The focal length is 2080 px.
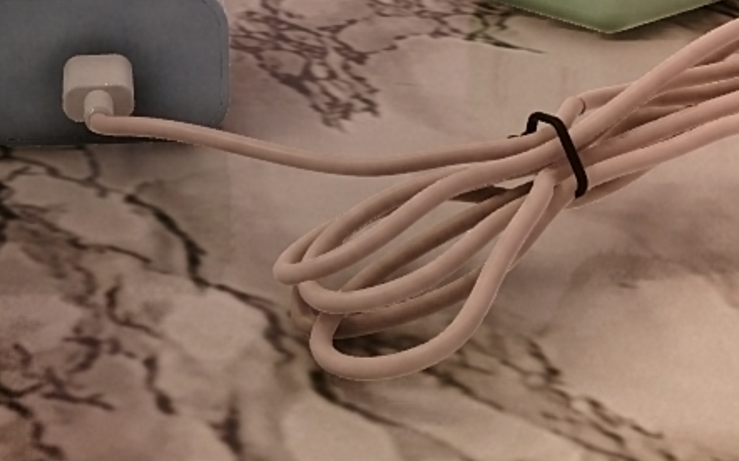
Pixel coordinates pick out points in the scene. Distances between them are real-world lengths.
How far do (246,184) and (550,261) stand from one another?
0.179ft

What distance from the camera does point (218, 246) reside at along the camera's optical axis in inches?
12.07

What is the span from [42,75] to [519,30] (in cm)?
10.9

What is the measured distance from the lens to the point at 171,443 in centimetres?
25.0

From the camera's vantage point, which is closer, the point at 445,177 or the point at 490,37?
the point at 445,177

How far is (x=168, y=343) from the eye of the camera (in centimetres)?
27.6

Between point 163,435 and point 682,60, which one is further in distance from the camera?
point 682,60

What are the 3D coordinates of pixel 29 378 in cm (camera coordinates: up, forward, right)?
(-1.9, 26.6, -4.3)

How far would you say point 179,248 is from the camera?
306 millimetres

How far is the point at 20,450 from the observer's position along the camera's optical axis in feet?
0.81

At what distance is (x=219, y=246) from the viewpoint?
0.31 metres

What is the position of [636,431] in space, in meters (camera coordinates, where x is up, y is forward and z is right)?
(-0.025, 0.254, 0.033)

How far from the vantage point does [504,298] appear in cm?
29.1

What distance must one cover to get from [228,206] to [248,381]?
6.1 cm

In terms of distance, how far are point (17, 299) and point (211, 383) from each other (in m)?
0.04

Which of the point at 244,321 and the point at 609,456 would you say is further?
the point at 244,321

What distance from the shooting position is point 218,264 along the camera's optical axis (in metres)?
0.30
